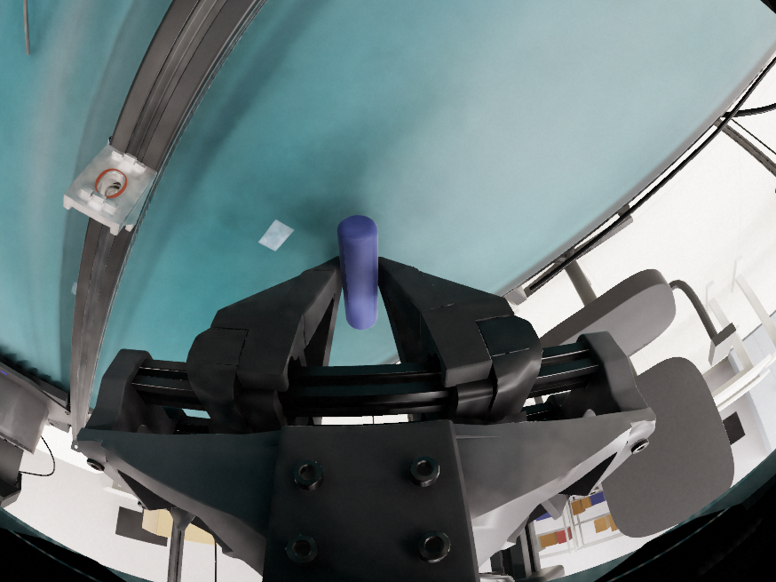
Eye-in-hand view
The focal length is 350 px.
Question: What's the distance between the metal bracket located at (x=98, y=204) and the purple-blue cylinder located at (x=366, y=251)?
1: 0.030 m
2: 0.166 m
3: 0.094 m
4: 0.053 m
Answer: 3

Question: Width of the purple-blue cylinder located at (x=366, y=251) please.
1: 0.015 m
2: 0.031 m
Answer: 1

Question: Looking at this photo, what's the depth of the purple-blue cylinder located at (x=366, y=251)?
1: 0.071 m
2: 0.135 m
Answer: 2

